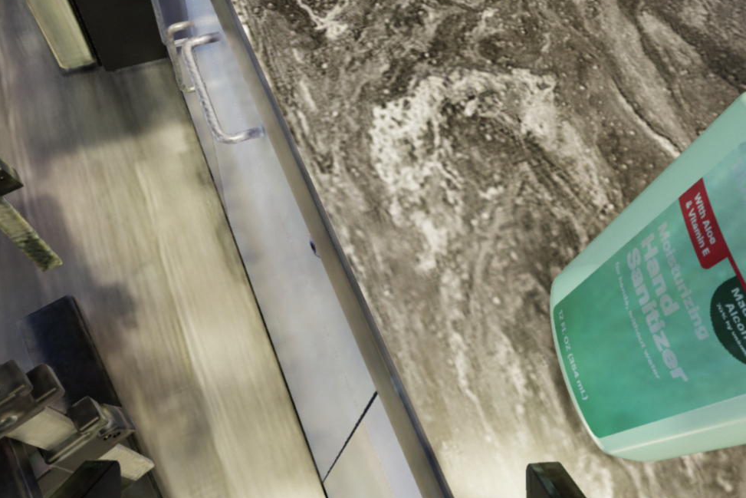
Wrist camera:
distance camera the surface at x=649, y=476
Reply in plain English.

Close to 0.206 m.

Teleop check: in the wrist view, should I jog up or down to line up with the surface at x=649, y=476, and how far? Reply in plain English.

Target offset 0.037 m down.

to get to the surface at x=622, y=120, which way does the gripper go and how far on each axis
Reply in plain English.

0.141 m right, 0.100 m up and 0.157 m forward from the fingertips.

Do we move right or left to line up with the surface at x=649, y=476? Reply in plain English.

My answer: right.

